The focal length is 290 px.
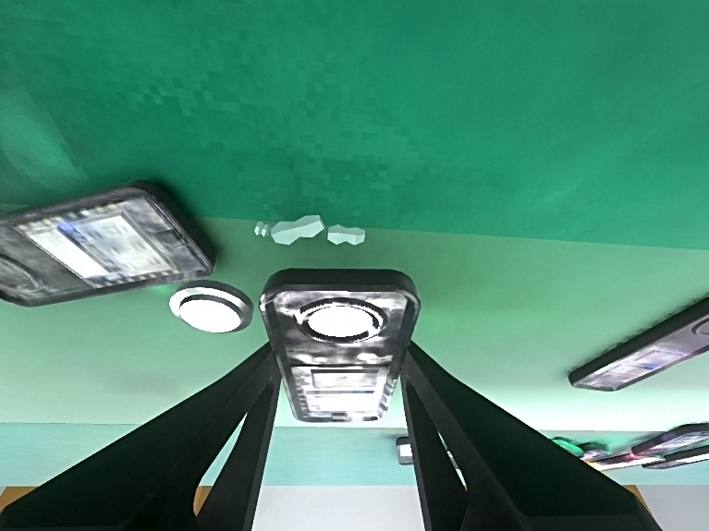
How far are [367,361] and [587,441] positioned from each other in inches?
17.51

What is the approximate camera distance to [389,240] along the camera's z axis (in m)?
0.131

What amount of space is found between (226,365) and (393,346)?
16.1cm

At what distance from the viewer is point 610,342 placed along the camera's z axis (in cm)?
19.7

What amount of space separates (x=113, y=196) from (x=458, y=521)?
0.486 feet

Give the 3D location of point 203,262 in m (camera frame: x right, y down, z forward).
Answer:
(-0.066, -0.001, 0.129)

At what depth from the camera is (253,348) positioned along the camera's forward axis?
197mm

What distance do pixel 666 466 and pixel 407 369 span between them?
654mm

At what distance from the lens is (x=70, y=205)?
105 millimetres

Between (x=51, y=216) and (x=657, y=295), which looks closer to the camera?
(x=51, y=216)

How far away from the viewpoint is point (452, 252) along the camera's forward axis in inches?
5.38

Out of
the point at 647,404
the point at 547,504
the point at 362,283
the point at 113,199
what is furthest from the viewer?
the point at 647,404

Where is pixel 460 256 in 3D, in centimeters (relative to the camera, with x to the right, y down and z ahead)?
(5.1, -0.4, 13.8)

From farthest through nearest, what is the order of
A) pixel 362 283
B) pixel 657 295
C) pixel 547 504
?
1. pixel 657 295
2. pixel 362 283
3. pixel 547 504

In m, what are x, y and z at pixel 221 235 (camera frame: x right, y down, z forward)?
(-0.058, -0.013, 0.128)

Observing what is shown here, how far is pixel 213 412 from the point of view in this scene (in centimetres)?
6.3

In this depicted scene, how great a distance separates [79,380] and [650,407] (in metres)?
0.517

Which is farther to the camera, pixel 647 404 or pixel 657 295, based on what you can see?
pixel 647 404

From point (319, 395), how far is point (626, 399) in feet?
1.033

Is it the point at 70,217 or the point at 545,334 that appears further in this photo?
the point at 545,334

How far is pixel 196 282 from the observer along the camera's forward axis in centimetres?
8.0

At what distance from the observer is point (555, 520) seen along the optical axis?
0.126 ft

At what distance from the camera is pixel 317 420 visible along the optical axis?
15.4 centimetres
